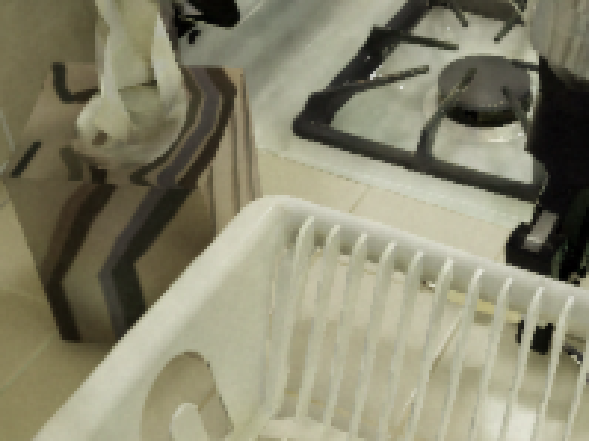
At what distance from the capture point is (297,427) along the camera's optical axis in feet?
1.807

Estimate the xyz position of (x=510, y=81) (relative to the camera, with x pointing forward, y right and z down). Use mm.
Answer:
(837, 183, -116)

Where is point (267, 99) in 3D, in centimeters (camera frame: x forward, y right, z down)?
(84.8, -1.8, -9.8)

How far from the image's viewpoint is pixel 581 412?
561 mm

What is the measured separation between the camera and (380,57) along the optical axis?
2.884ft

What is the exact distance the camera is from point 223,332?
514 millimetres

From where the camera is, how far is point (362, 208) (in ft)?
2.332

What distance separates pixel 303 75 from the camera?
0.874 m

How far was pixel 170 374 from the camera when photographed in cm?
60.7

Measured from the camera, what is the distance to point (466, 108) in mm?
822
